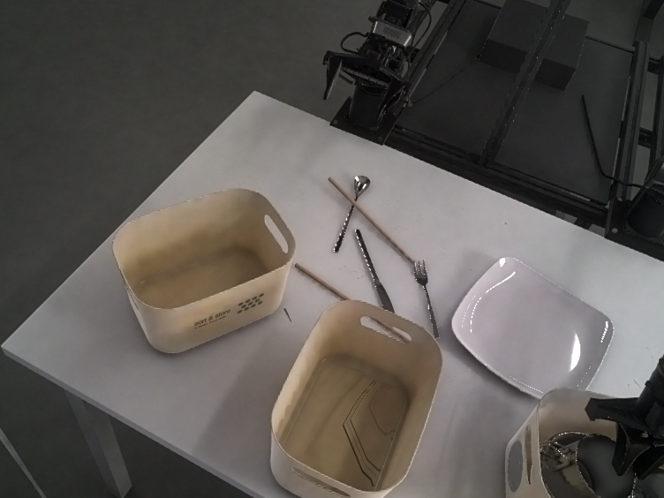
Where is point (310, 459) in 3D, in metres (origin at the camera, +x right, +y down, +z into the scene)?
(-0.030, 0.293, 0.843)

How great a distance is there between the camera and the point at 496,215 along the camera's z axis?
1.203 m

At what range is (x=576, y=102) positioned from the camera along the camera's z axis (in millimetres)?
1533

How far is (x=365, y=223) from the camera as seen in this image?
1.139m

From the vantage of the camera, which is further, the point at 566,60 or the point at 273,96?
the point at 273,96

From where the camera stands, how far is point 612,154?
1.421 metres

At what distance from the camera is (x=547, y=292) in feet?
3.577

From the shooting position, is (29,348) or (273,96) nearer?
(29,348)

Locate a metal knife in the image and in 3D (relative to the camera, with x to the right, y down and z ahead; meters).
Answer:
(386,306), at (0.091, 0.097, 1.022)

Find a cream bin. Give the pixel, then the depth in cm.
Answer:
(222, 246), 103.2 cm

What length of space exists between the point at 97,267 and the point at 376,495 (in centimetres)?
58.4

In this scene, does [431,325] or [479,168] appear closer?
[431,325]

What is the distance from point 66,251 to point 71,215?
0.150 meters

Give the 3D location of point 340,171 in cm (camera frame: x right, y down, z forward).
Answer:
(1.7, -15.6, 121.7)

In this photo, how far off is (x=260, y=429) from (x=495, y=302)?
464 millimetres

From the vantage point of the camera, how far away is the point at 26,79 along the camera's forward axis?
7.796 ft

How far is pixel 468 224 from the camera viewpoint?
117.7 cm

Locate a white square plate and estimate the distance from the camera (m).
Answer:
(562, 351), 1.017 m

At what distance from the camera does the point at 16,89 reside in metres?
2.329

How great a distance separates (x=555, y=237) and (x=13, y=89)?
2.120 meters
